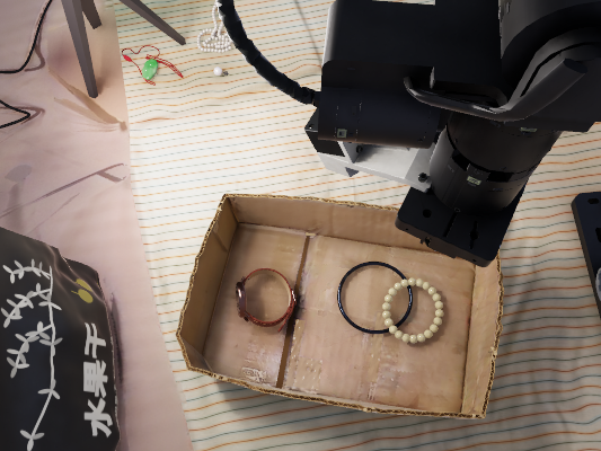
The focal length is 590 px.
<question>Straight-line distance, the white pearl necklace seen at <210, 50> to the point at <390, 43> in mm?</question>
<answer>About 463mm</answer>
<question>the depth at the white pearl necklace seen at <210, 50> in mm?</question>
<answer>About 688mm</answer>
<question>Tell me the distance from the viewpoint to the wristwatch seen at <240, 304>. In mm, please.</question>
<answer>About 530mm</answer>
<question>Distance between the wristwatch seen at <240, 304> and the cream bead bracelet seen at <395, 332> please
In mm, please.</question>
<answer>About 140mm</answer>
<question>The black snack bag seen at <14, 329> or the cream bead bracelet seen at <395, 332>, which one's closer?</question>
<answer>The black snack bag</answer>
<question>The ring light seen at <76, 10> vs the point at <390, 43>, which is nearer the lens?</question>
<answer>The point at <390, 43></answer>
<question>Looking at this photo, what's the depth of the green jade pendant seen at <149, 71> in mm?</question>
<answer>About 677mm</answer>
<question>What's the extra depth of the point at <158, 54> beyond the point at <414, 289> in mm?</question>
<answer>About 135mm</answer>
